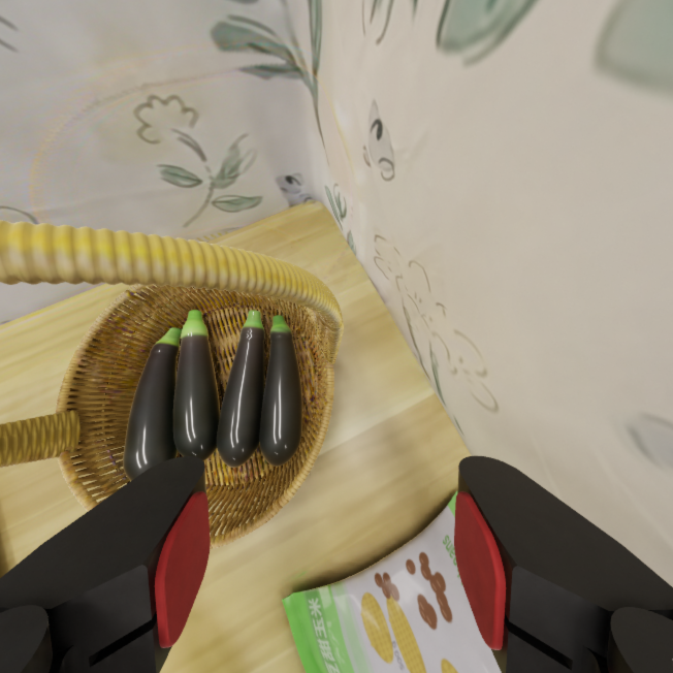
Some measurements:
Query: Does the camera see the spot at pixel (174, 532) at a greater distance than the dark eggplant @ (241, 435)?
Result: no
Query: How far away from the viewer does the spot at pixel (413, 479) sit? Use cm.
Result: 28.8 cm
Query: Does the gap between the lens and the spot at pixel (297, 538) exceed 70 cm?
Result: no
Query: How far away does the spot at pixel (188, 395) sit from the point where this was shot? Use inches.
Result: 9.9 in
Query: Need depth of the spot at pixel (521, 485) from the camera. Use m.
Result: 0.095 m
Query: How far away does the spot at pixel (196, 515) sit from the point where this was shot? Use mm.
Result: 92 mm
